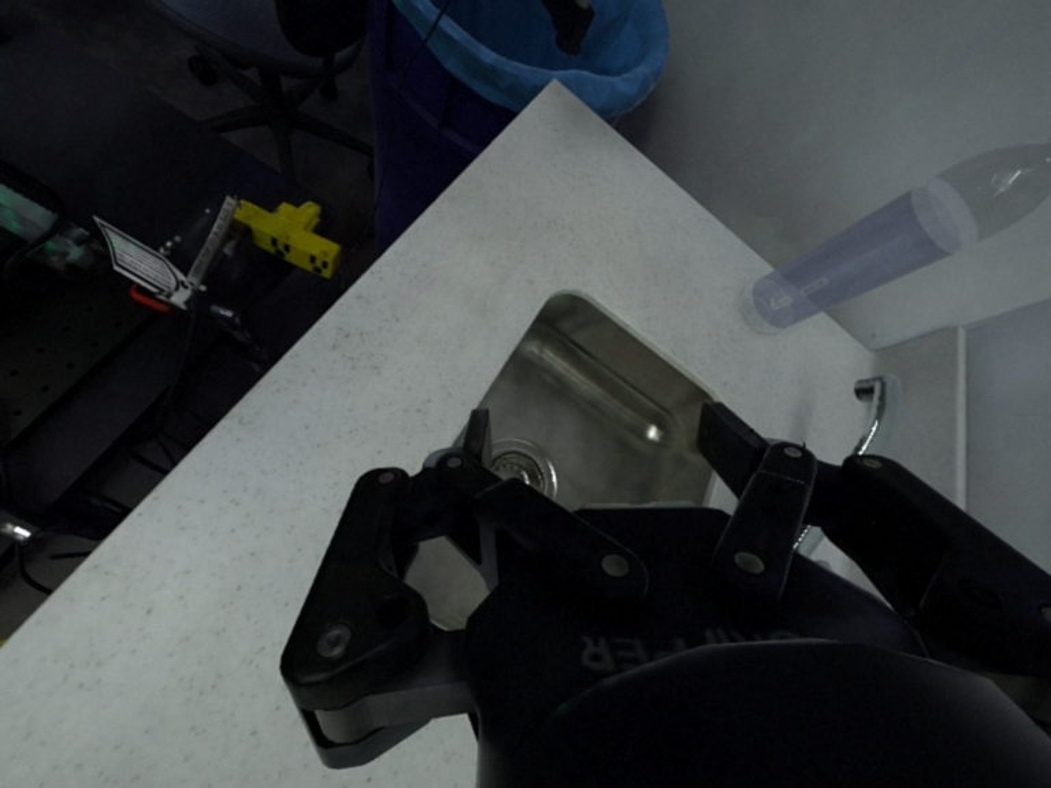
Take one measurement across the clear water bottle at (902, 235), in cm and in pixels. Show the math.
True size ≈ 7.1 cm
Edges: (886, 203), (919, 269)
Size in pixels = sqrt((919 - 886)^2 + (269 - 203)^2) = 74 px
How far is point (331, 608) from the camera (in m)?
0.072
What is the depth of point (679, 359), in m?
0.464
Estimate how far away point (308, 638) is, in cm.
6.7
